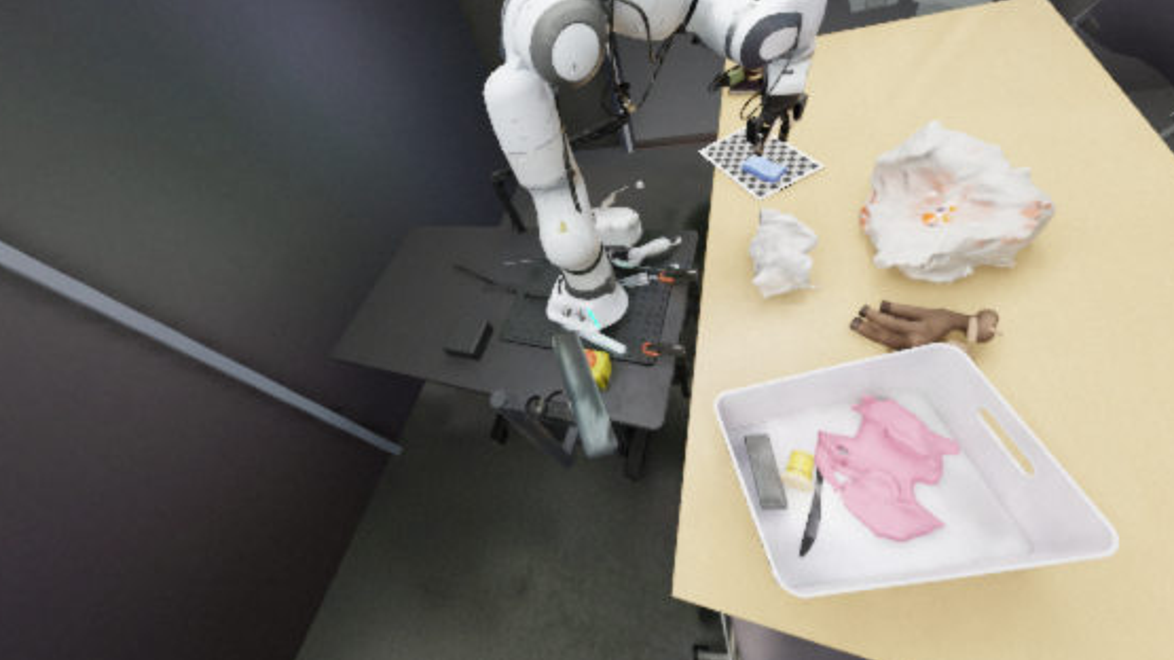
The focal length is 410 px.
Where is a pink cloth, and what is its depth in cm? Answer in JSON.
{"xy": [893, 508], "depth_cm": 65.4}
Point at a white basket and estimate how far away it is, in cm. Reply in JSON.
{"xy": [982, 532], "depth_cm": 62.5}
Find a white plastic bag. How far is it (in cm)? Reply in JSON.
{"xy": [938, 159], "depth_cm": 86.5}
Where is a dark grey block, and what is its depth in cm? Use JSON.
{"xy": [758, 462], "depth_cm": 74.8}
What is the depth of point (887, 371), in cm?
70.5
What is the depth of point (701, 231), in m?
2.444
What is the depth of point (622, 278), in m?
1.176
